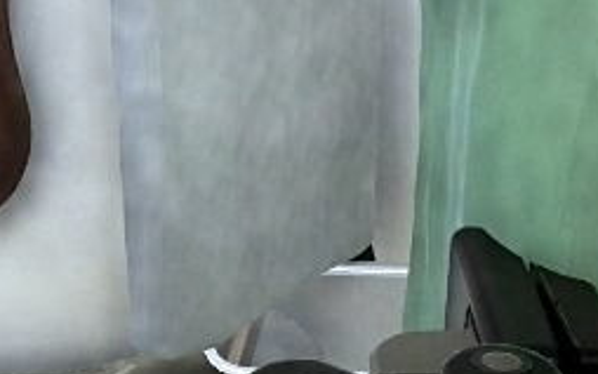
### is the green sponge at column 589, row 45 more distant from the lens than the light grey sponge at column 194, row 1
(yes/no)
No.

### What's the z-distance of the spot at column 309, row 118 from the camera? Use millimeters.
275

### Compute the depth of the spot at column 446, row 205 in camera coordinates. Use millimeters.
197

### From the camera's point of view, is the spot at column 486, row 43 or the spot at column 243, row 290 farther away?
spot at column 243, row 290

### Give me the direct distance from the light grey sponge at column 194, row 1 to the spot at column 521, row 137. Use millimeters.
99

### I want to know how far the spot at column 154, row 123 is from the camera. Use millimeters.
243

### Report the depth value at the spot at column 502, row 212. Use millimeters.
159

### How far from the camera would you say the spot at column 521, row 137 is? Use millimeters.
154

